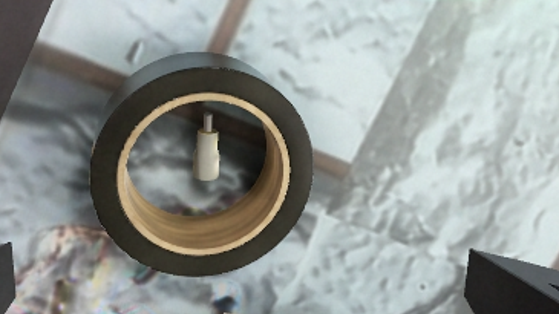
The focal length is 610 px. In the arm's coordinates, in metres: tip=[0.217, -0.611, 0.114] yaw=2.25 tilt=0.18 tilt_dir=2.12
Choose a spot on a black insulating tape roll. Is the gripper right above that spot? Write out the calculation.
Black insulating tape roll: pixel (248, 233)
Where the gripper would land: (201, 179)
Error right in the image ≈ 0.009 m
Error up in the image ≈ -0.008 m
Image right, in the arm's axes = (cos(yaw), sin(yaw)) = (cos(2.25), sin(2.25)) = (-0.628, 0.778)
Image up, in the arm's axes = (-sin(yaw), cos(yaw)) = (-0.778, -0.628)
Move = error right * image right + error up * image up = 0.009 * (-0.628, 0.778) + (-0.008) * (-0.778, -0.628) = (0.001, 0.012) m
New position = tip + move = (0.217, -0.611) + (0.001, 0.012) = (0.218, -0.599) m
Distance to move = sqrt(0.001^2 + 0.012^2) = 0.012 m
Lined up (within 0.02 m)? 0.012 < 0.02, so yes
